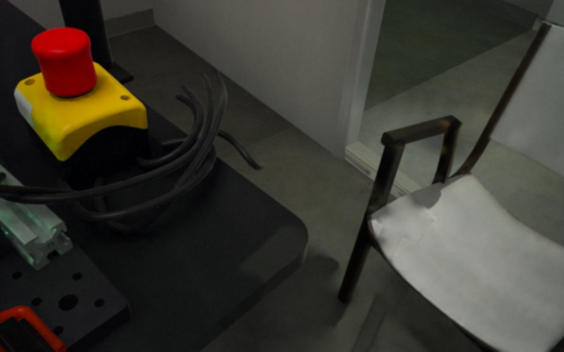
To grasp the emergency stop button seen at <74, 62>, the gripper must open about 0.035 m.
Measured from the camera, the emergency stop button seen at <74, 62> is 0.343 m away.
Along the camera's viewing axis, the chair seen at <510, 304> is 0.961 m out.
The distance from the emergency stop button seen at <74, 62> to the chair seen at <510, 304> is 0.907 m.
